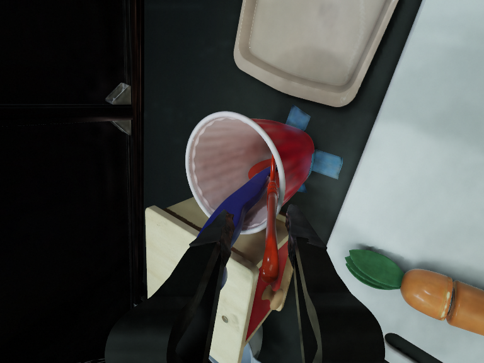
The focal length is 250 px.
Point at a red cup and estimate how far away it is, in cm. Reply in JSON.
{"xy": [232, 157], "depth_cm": 26.0}
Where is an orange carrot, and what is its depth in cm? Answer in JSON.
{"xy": [421, 296], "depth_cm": 21.3}
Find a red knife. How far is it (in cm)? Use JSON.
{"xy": [272, 271], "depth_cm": 10.7}
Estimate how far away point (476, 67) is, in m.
0.185
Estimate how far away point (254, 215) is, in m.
0.226
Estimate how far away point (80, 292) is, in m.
0.464
